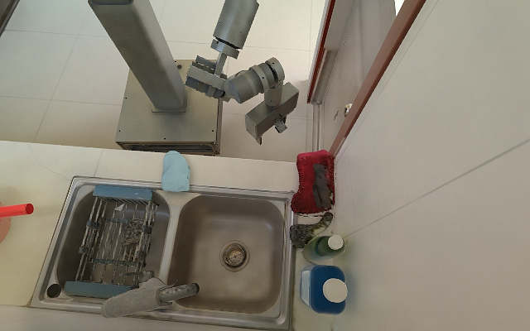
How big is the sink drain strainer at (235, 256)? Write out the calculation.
Real span: about 8.2 cm
Opposite edges: (223, 256), (244, 256)
Apparent span = 244 - 223 = 21 px
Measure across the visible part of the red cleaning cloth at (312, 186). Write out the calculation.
Real span: about 21.2 cm
Opposite edges: (312, 151), (312, 213)
Apparent span = 213 - 151 = 62 px
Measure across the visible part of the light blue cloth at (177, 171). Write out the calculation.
Real span: about 9.2 cm
Opposite edges: (163, 170), (190, 172)
Apparent span = sqrt((190 - 163)^2 + (172 - 170)^2) = 27 px
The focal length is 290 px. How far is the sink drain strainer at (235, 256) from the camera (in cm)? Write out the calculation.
Distance from the camera = focal length * real span / apparent span = 290 * 8.2 / 21 = 113.2 cm
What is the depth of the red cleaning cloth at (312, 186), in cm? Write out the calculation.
Distance from the camera = focal length * real span / apparent span = 290 * 21.2 / 62 = 99.2 cm
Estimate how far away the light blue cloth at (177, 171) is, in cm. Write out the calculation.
Distance from the camera = focal length * real span / apparent span = 290 * 9.2 / 27 = 98.8 cm
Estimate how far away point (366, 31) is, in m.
1.052
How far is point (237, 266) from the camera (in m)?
1.066
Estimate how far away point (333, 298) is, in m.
0.596
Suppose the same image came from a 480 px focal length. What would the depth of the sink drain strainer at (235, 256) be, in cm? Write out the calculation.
Distance from the camera = focal length * real span / apparent span = 480 * 8.2 / 21 = 187.4 cm
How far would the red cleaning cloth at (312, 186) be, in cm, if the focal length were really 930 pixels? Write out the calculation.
Distance from the camera = focal length * real span / apparent span = 930 * 21.2 / 62 = 318.0 cm
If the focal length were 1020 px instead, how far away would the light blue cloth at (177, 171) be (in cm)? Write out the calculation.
Distance from the camera = focal length * real span / apparent span = 1020 * 9.2 / 27 = 347.6 cm
